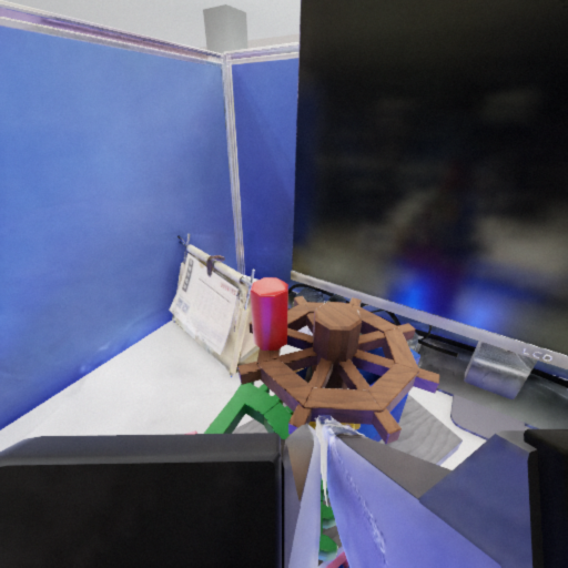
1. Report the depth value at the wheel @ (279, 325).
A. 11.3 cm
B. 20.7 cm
A.
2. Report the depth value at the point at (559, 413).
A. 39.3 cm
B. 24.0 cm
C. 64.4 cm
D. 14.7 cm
A.
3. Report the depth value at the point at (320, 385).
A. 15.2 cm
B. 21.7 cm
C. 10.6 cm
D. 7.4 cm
C.
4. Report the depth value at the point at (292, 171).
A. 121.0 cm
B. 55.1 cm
B.
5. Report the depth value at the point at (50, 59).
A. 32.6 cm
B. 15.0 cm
A.
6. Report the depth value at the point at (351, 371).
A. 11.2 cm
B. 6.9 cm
A.
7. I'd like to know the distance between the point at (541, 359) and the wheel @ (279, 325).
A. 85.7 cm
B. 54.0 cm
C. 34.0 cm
C.
